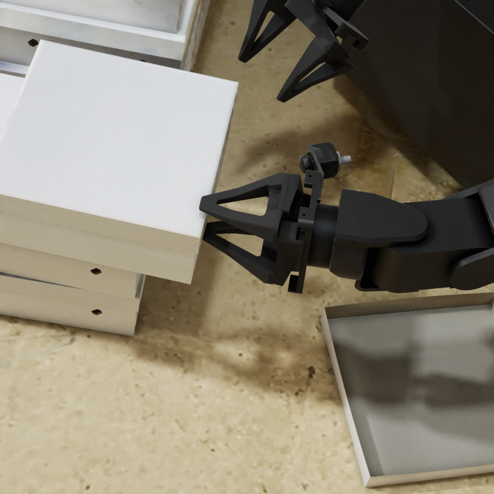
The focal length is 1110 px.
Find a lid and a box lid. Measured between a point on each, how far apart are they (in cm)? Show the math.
Lid: at (99, 163), depth ≈ 100.9 cm
Box lid: at (440, 392), depth ≈ 117.9 cm
Gap across the image ≈ 41.0 cm
Depth gap = 117.9 − 100.9 = 17.0 cm
Distance = √(gap across the image² + depth gap²) = √(41.0² + 17.0²) = 44.4 cm
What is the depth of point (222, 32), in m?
1.466
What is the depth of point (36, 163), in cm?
99.9
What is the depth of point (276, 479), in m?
1.096
